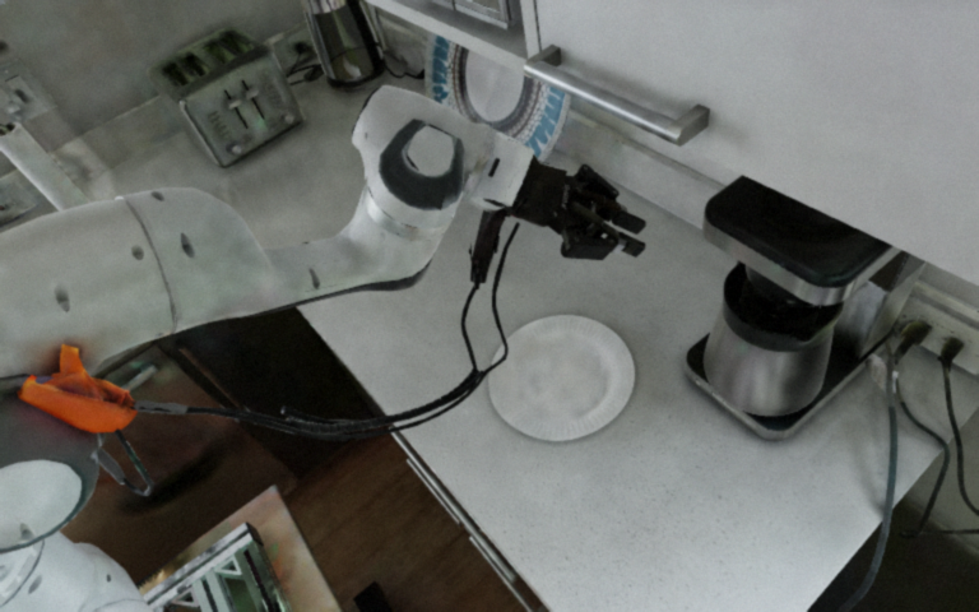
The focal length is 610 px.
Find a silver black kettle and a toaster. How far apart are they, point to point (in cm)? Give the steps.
Silver black kettle: pixel (344, 23), depth ≈ 150.2 cm
Toaster: pixel (217, 98), depth ≈ 139.5 cm
Difference across the image ≈ 34.7 cm
Depth difference = 150.2 - 139.5 = 10.7 cm
Distance = √(difference across the image² + depth difference²) = √(34.7² + 10.7²) = 36.3 cm
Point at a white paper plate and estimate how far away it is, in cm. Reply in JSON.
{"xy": [529, 388], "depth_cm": 95.8}
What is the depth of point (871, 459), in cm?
79.9
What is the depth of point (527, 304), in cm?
106.8
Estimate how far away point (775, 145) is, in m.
0.423
